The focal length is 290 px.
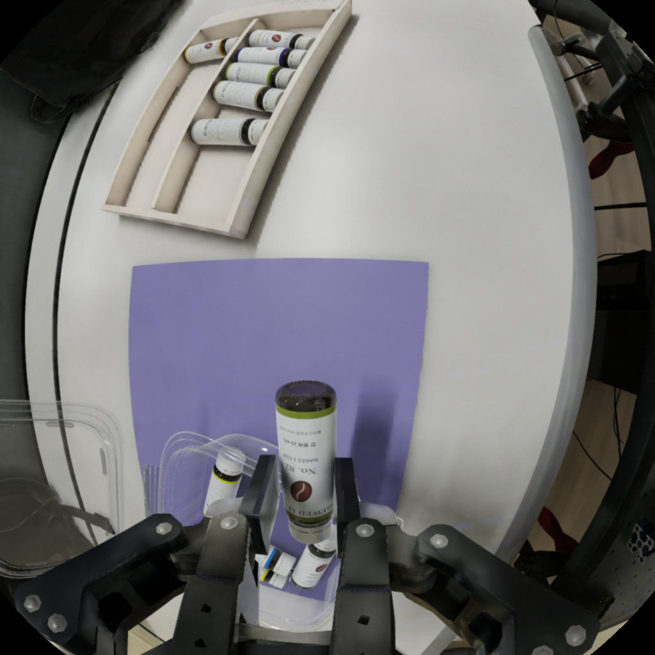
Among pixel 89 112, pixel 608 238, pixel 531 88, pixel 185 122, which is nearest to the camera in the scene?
pixel 531 88

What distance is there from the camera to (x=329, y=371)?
0.631 ft

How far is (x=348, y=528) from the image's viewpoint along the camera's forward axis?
66 mm

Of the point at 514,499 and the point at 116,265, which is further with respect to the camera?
the point at 116,265

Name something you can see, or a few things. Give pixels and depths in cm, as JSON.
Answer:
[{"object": "white bottle", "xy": [305, 398], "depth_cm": 9.8}]

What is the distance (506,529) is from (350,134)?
0.341 meters

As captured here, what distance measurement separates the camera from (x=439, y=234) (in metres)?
0.175

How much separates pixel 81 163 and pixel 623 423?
173.4cm

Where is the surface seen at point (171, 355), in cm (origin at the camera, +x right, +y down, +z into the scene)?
(-13.4, 2.4, 22.2)

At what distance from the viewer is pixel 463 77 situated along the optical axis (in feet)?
0.526

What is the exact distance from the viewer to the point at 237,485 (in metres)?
0.196

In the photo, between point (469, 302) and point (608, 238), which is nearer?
point (469, 302)

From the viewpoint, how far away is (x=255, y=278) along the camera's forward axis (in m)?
0.202

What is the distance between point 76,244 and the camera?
0.262 m

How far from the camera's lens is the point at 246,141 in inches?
7.27

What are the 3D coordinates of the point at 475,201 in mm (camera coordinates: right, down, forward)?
(102, -86, 168)

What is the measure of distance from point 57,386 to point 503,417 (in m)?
0.541

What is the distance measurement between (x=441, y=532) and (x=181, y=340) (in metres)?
0.223
